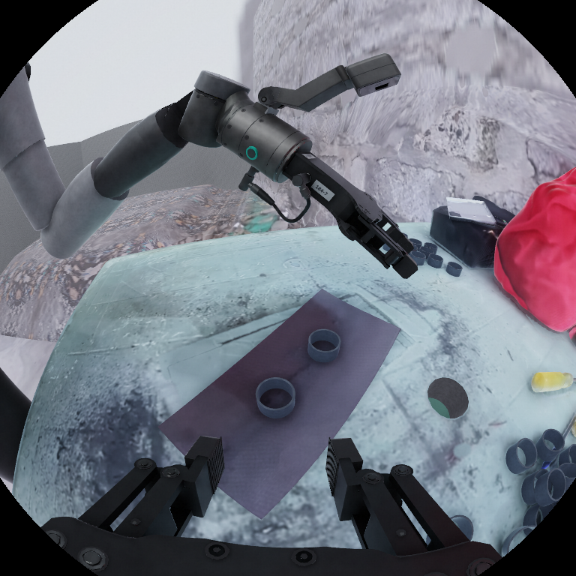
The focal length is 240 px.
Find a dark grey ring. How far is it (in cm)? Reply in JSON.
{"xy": [321, 356], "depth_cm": 20.2}
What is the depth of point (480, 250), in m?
0.343
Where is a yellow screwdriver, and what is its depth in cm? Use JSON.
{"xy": [537, 381], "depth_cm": 13.5}
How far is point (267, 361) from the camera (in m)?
0.206
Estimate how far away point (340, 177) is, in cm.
21.0
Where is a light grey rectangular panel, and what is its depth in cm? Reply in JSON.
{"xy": [472, 207], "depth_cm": 38.6}
